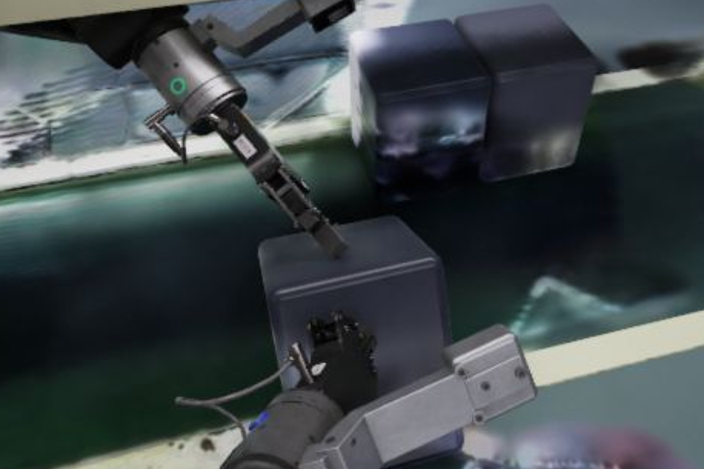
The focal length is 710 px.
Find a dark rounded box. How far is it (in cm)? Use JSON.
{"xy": [541, 62], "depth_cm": 90.3}
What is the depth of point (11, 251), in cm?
89.8
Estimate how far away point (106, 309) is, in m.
0.835
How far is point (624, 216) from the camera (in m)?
0.969
